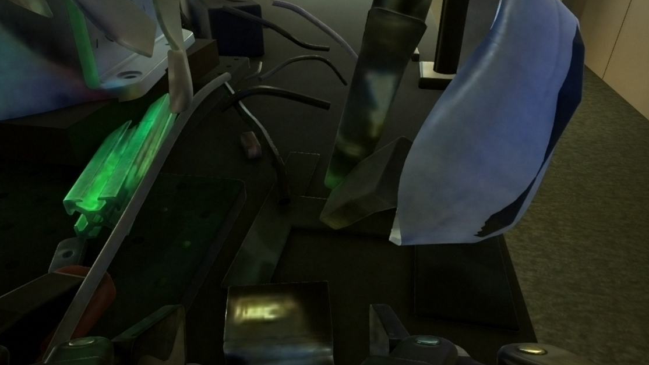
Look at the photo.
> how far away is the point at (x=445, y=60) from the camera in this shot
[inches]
It's about 16.5 in away.
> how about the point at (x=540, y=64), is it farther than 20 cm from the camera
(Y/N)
N
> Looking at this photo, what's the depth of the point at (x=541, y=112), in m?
Depth: 0.101 m.
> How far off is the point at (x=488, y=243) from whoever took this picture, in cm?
About 22.4 cm from the camera.
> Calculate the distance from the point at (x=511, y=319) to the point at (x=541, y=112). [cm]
Roughly 11.7 cm.
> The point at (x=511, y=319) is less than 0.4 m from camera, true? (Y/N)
Y
